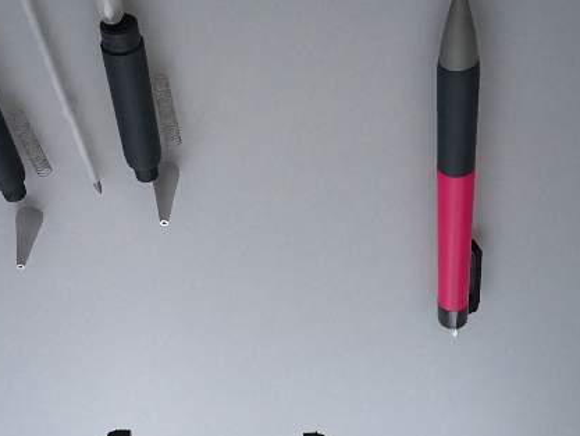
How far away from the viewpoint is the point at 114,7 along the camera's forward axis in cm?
15.0

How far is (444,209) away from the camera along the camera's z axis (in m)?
0.207

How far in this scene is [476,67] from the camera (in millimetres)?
170

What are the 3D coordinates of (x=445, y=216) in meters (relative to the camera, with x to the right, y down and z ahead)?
(0.044, 0.000, 0.209)

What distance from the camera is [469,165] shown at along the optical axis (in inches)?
7.59

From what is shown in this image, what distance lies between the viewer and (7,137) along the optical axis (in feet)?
0.567

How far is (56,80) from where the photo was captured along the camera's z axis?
0.165m

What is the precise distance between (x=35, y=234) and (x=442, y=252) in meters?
0.122

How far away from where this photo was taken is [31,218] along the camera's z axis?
0.199m

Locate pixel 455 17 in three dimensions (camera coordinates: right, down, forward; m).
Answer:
(0.036, -0.044, 0.160)

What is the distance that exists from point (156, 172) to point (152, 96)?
2.5cm

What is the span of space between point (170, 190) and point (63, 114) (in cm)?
3.4

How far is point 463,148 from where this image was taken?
0.187 metres

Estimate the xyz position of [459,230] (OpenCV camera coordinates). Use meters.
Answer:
(0.049, 0.004, 0.212)

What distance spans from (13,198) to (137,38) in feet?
0.203

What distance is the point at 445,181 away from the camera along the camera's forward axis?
0.198 meters

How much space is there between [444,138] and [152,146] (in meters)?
0.074
